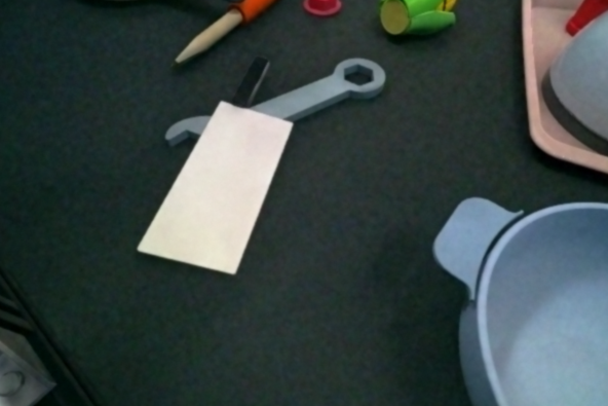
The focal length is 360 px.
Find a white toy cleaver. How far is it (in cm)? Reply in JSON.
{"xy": [217, 226], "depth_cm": 19.7}
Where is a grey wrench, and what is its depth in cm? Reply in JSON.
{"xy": [278, 108], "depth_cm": 24.7}
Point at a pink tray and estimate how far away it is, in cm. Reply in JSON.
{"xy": [546, 4], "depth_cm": 33.5}
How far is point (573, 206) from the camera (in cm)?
15.0
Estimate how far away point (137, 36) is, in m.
0.305
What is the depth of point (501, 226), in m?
0.144
